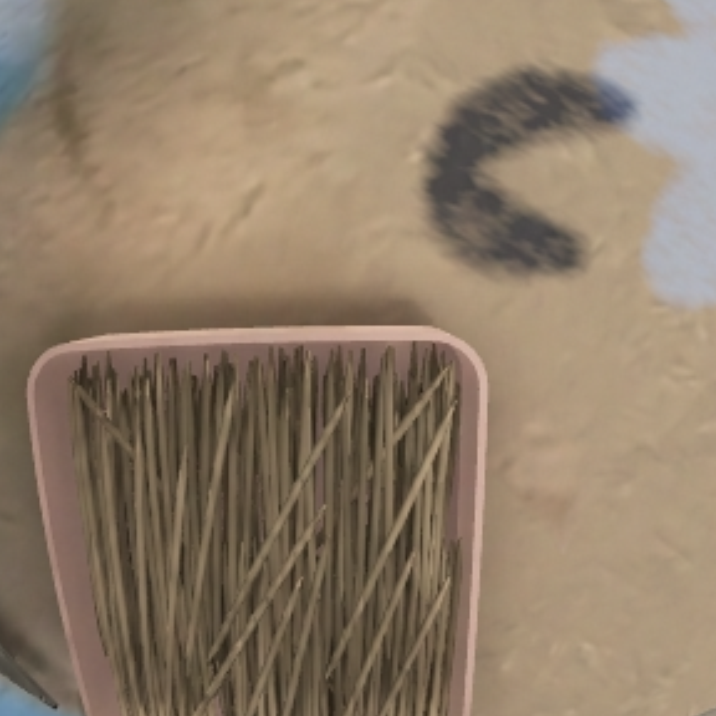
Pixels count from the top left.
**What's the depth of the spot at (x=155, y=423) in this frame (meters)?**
Approx. 0.113 metres.

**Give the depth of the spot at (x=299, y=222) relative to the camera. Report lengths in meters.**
Approx. 0.120 metres.

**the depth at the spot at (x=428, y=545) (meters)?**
Approx. 0.113 metres.

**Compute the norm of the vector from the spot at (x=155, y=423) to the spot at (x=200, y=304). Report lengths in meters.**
Approx. 0.025 metres.

